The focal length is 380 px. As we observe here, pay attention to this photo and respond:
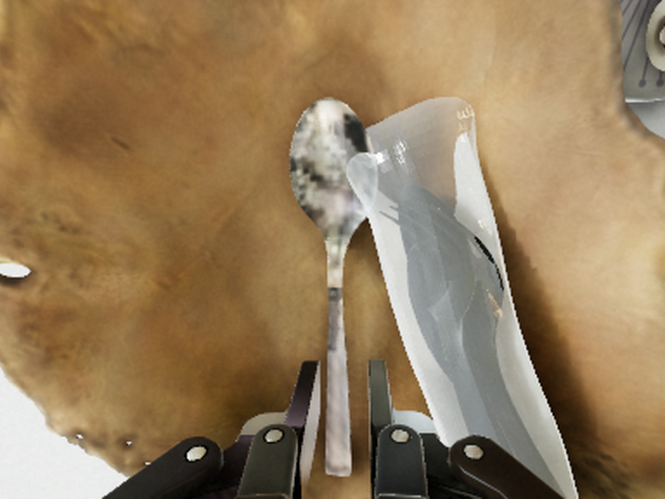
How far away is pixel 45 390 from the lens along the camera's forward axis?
0.155m

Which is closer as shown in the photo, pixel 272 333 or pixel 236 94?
pixel 236 94

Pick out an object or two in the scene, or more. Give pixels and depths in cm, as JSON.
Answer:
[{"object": "plastic packaging", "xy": [452, 368], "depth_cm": 12.7}, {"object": "silver spoon", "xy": [343, 212], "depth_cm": 15.4}]

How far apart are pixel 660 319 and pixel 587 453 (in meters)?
0.056

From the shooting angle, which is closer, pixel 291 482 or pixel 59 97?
pixel 291 482

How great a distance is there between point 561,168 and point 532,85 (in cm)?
2.8

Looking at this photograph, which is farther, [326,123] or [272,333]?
[272,333]

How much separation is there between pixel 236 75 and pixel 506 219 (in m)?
0.106

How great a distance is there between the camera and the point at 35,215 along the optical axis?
139 millimetres

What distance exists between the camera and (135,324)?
0.523ft

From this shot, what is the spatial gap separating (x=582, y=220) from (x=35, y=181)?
18.1 centimetres

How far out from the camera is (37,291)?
0.483 ft

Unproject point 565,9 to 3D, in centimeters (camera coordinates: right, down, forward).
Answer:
(6.4, -6.6, 10.0)

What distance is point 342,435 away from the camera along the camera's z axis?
0.175 m

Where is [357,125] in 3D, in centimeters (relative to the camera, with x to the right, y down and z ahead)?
(0.9, -4.2, 13.1)

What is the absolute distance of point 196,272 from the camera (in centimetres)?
16.0

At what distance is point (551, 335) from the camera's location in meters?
0.137

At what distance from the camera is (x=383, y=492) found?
0.277 feet
